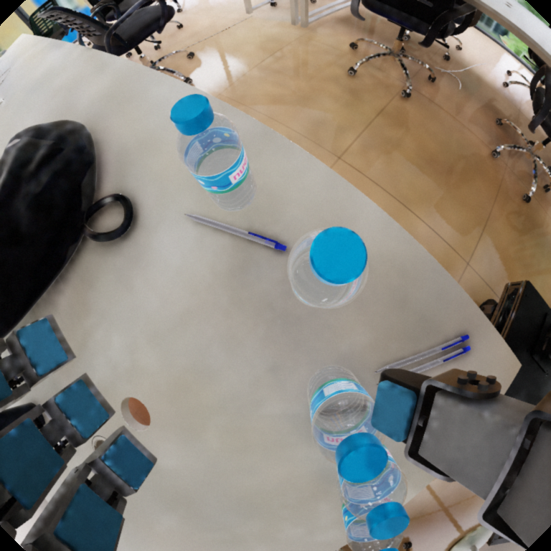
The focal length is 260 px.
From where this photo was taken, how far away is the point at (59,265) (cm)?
29.5cm.
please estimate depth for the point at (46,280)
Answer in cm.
28.5cm.
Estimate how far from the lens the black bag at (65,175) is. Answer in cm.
27.5cm.
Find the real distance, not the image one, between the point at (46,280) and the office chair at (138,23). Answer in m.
1.520m.
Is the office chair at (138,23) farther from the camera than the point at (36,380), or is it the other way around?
The office chair at (138,23).
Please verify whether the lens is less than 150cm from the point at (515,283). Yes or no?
Yes.
